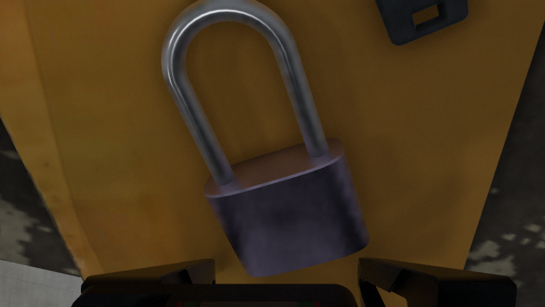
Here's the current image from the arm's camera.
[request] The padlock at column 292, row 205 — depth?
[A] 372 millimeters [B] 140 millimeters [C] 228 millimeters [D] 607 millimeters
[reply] B
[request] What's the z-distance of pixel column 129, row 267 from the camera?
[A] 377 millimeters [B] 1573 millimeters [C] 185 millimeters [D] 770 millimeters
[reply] C
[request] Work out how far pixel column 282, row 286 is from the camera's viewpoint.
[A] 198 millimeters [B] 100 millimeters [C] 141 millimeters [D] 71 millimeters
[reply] B
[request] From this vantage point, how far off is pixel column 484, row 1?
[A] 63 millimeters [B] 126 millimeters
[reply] B
